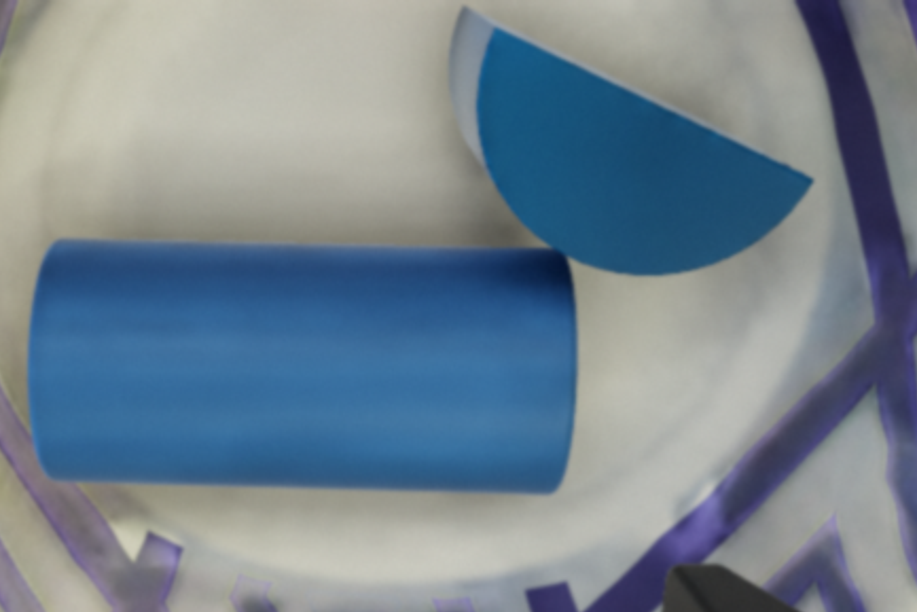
[request] What's the minimum gripper opening that fits around the half-round blue block at x=668, y=202 in meters? Answer in JSON.
[reply] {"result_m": 0.018}
[request] Does the blue cylinder at x=138, y=390 measure less than 0.014 meters from side to side? Answer in JSON.
[reply] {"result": false}
[request] What's the real length of the blue cylinder at x=138, y=390, longest dimension in meters? Answer in JSON.
[reply] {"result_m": 0.060}
[request] Give me the depth of the blue cylinder at x=138, y=390. Give it in meters. Answer in JSON.
[reply] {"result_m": 0.147}
[request] How far is the half-round blue block at x=668, y=202 to the blue cylinder at x=138, y=390 in meters? Answer in JSON.
[reply] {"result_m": 0.059}
[request] Work out how long the half-round blue block at x=668, y=202 is. Give it in meters. Answer in JSON.
[reply] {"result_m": 0.036}
[request] the depth at the half-round blue block at x=668, y=202 in meters? Answer in JSON.
[reply] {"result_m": 0.136}
